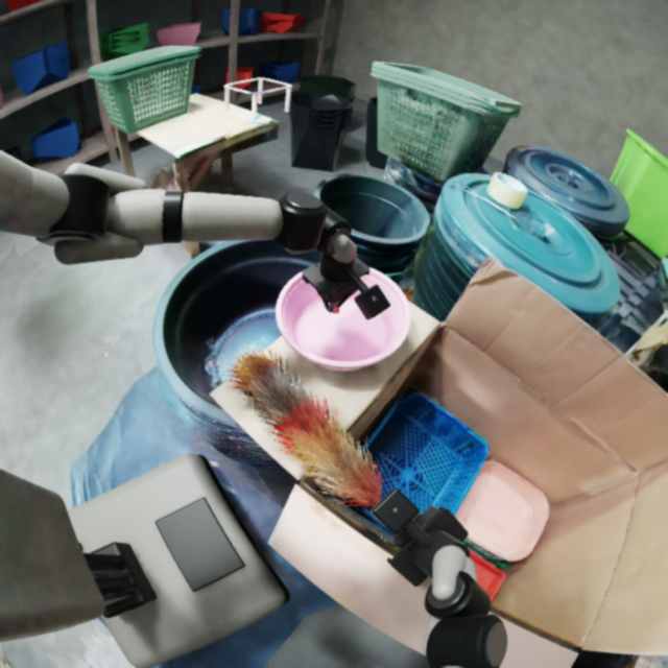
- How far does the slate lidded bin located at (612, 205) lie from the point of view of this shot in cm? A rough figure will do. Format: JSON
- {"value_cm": 83}
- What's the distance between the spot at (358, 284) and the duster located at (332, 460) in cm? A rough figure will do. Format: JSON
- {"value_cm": 27}
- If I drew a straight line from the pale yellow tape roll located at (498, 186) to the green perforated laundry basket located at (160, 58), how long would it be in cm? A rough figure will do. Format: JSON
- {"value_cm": 131}
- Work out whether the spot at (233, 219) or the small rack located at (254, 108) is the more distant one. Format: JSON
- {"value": "small rack located at (254, 108)"}
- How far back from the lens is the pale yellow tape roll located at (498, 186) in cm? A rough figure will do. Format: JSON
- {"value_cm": 69}
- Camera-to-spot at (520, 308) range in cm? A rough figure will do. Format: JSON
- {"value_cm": 57}
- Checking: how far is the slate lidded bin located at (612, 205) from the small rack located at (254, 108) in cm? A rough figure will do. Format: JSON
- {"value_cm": 139}
